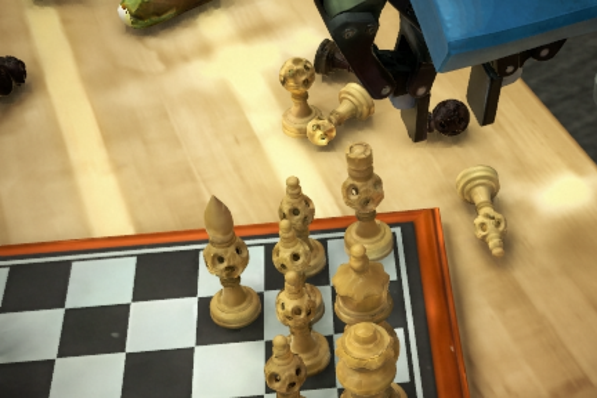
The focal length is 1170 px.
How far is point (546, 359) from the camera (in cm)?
66.7
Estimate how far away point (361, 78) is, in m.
0.530
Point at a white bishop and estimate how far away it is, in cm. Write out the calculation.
Location: (235, 310)
Endpoints: (206, 264), (250, 258)
Size in the image = sqrt((250 - 206)**2 + (264 - 258)**2) = 44 px
True size ~ 2.5 cm
Depth = focal length * true size / size in the image = 1170 * 2.5 / 44 = 66.5 cm
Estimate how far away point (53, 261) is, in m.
0.726
